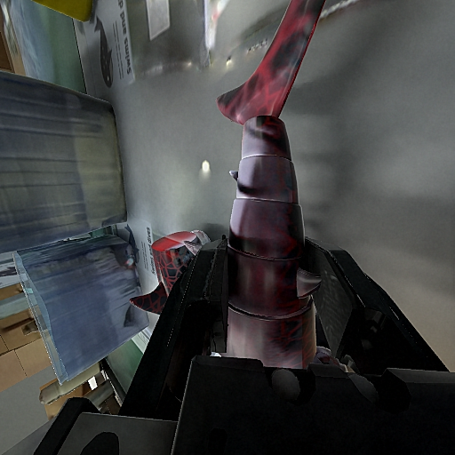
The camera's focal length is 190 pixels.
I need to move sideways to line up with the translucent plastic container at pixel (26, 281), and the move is thirty centimetres left.
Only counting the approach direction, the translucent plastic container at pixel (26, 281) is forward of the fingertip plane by eight centimetres.
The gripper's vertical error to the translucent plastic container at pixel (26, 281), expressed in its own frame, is thirteen centimetres down.
